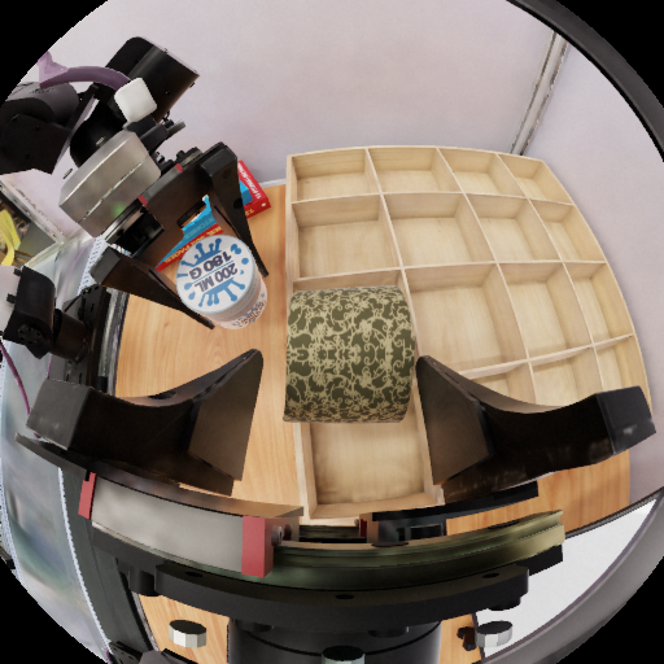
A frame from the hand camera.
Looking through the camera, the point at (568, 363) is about 0.252 m away.
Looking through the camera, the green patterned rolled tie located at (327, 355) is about 0.143 m away.
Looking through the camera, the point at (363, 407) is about 0.152 m away.
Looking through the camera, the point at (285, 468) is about 0.249 m away.
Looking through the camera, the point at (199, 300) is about 0.173 m away.
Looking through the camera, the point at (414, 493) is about 0.227 m away.
